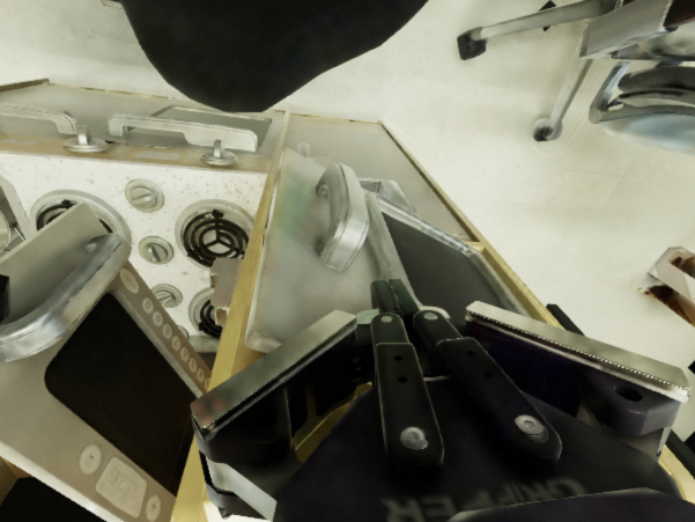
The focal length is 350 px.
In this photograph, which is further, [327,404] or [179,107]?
[179,107]

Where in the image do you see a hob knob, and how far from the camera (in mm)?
(143, 197), 507 mm

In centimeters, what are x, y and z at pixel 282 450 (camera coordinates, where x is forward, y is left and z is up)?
(8.0, 1.5, -4.4)

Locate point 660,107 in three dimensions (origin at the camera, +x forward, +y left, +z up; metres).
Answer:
(0.534, -0.487, 0.239)

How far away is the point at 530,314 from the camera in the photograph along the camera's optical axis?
12.82 inches

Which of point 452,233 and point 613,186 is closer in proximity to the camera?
point 452,233

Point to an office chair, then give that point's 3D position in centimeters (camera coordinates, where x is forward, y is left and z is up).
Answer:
(616, 26), at (52.1, -40.7, 35.4)

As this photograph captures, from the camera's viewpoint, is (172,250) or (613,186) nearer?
(172,250)

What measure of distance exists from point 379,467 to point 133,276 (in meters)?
0.304

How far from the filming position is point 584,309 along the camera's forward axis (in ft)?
5.140

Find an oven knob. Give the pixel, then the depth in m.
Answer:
[82, 137], 0.508 m

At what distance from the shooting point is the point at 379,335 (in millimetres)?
116

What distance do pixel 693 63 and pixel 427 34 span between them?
0.832 metres

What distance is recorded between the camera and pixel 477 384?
8.7cm

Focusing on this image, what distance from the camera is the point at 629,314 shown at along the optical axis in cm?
161.3

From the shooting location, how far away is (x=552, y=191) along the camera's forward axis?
122.4 centimetres

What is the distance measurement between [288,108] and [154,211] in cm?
58.0

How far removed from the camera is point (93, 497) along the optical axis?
0.215m

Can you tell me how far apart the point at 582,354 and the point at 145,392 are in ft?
1.044

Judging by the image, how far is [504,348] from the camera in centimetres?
11.7
